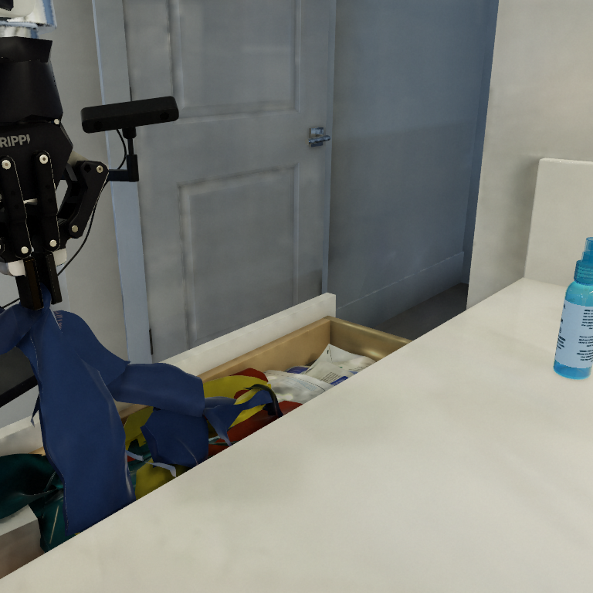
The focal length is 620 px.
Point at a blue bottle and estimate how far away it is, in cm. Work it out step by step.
Position in the image: (570, 334)
Edges: (571, 379), (590, 265)
Apparent size = √((590 - 571)² + (379 - 265)²) = 116 px
True size ≈ 10.3 cm
Depth = focal length × true size / apparent size = 620 × 10.3 / 116 = 55.1 cm
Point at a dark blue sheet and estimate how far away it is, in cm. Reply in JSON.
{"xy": [48, 344], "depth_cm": 44.7}
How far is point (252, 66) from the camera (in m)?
2.02
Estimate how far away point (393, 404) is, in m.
0.51
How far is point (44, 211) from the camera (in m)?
0.42
